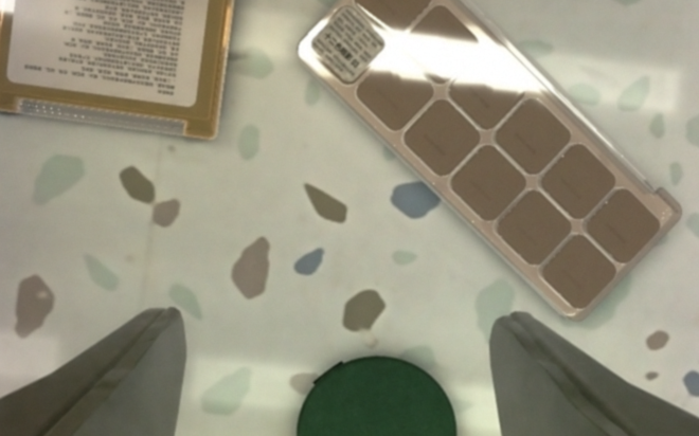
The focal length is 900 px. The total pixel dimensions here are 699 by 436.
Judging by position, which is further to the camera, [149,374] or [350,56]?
[350,56]

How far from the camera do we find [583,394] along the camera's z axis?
10.8cm

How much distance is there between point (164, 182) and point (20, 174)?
1.81 inches

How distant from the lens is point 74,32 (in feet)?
0.913

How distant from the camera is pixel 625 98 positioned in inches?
11.90

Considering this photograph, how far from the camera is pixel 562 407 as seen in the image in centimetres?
11.0

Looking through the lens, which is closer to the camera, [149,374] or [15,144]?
[149,374]

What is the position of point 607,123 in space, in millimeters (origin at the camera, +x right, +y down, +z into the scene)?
(87, -32, 302)

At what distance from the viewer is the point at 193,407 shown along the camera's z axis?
0.983 ft

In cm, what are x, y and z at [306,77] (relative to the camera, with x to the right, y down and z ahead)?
(-1.4, -4.6, 29.5)

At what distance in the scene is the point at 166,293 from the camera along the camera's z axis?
297 millimetres

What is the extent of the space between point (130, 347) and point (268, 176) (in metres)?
0.175

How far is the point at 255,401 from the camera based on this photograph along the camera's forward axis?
30.1 cm

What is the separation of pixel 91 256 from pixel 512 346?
19.2 cm

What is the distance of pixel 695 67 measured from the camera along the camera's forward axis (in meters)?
0.303

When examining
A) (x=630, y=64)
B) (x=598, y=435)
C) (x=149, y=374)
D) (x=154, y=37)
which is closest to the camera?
(x=598, y=435)

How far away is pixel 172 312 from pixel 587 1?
20.8cm
